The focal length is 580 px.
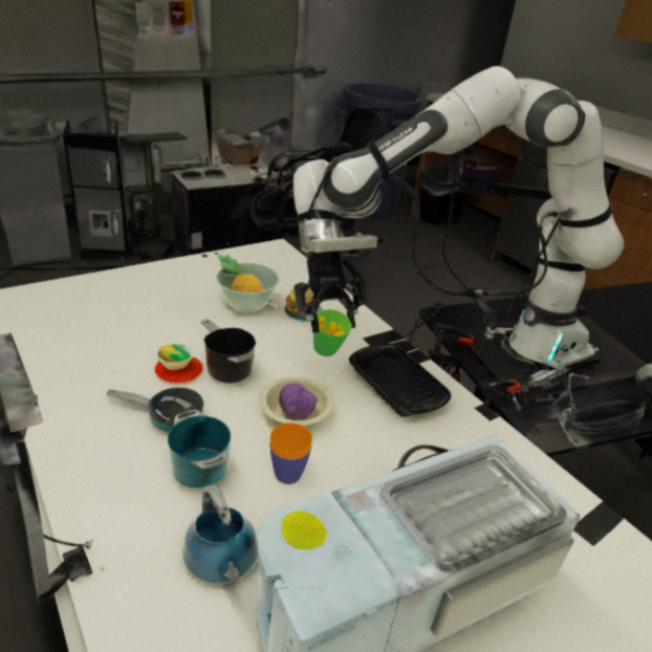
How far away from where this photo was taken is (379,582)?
70.0 cm

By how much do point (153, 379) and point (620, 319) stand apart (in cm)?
138.6

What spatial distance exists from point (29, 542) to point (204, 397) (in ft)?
1.650

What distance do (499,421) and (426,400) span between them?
16.8 cm

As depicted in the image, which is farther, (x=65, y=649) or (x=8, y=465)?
(x=8, y=465)

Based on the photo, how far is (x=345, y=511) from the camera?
0.794 m

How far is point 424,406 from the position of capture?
1271 millimetres

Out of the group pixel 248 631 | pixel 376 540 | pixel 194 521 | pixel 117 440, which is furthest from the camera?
pixel 117 440

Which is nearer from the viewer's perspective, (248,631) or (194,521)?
(248,631)

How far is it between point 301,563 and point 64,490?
0.536 metres

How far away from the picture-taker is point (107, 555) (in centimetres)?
92.8

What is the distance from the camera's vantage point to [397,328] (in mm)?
3029

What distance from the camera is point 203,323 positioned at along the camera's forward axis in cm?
137.9

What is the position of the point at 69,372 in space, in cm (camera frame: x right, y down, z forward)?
(-57.6, 10.5, 129.3)

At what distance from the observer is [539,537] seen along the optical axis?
0.796 metres

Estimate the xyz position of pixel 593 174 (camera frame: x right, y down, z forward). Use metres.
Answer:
(0.562, -0.318, 1.208)

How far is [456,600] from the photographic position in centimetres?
73.9
